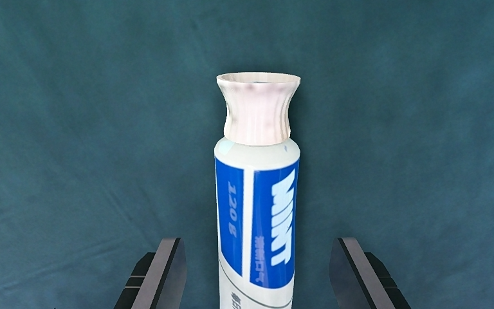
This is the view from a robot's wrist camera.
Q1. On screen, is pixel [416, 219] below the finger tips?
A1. Nope

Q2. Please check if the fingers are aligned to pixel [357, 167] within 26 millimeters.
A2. Nope

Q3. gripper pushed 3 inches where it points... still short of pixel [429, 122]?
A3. Nope

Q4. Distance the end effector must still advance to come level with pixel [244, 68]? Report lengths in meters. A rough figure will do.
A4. 0.04 meters

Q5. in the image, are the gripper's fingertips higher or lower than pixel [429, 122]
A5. Lower

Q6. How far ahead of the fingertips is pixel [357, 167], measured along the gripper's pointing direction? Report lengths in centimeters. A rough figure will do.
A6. 4 centimeters

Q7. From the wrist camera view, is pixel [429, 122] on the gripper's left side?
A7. Nope

